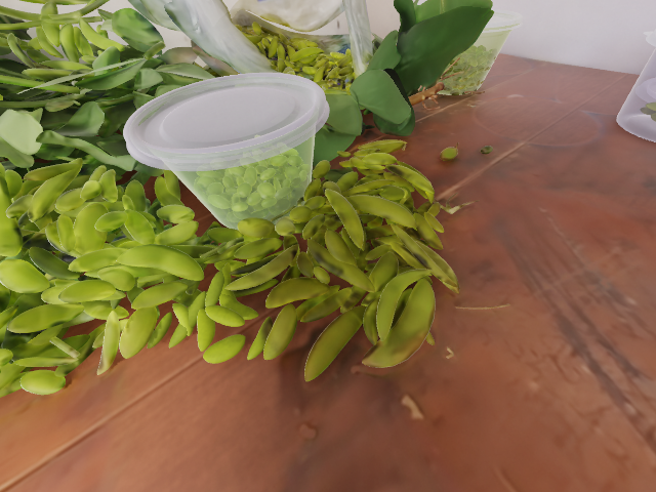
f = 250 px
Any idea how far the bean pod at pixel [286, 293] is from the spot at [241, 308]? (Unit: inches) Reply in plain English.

It comes to 1 inch.

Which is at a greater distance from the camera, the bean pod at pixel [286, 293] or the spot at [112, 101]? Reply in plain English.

The spot at [112, 101] is the more distant one.

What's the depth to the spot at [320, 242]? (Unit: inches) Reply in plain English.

7 inches.

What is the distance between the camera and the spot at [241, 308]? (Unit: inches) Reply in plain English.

Depth: 5 inches.

